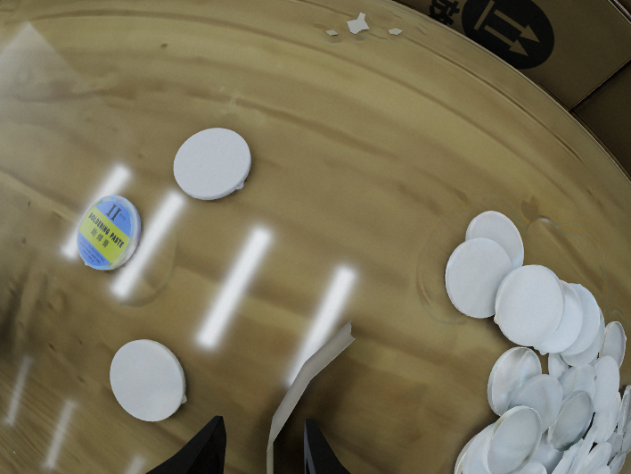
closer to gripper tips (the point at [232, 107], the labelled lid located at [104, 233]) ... the labelled lid located at [104, 233]
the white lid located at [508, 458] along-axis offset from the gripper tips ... 0.014 metres
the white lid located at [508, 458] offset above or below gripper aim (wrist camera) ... 0.080 metres down
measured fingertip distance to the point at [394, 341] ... 0.107 metres
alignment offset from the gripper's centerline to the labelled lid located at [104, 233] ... 0.119 metres to the left and 0.059 metres up
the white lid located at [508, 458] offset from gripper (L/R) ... 0.165 metres to the right
